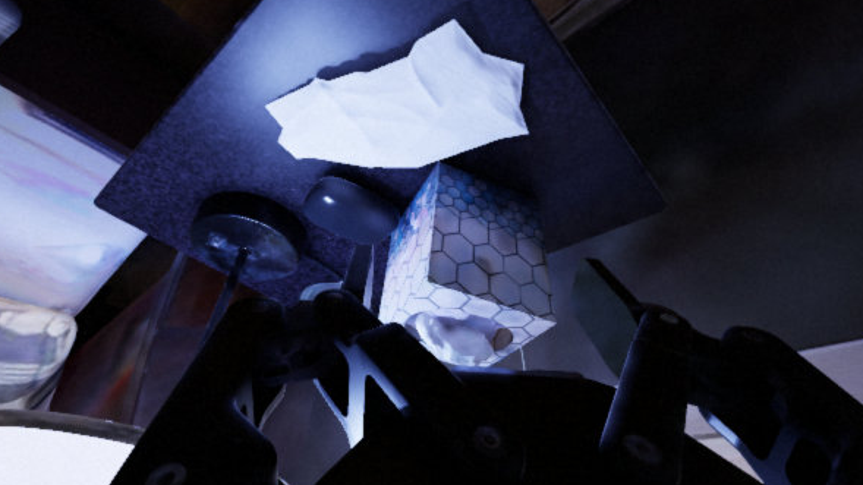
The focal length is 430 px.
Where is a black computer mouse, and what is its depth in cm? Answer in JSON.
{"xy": [362, 217], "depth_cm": 40.5}
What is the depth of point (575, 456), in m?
0.077
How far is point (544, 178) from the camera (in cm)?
39.1
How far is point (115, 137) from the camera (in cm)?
68.0
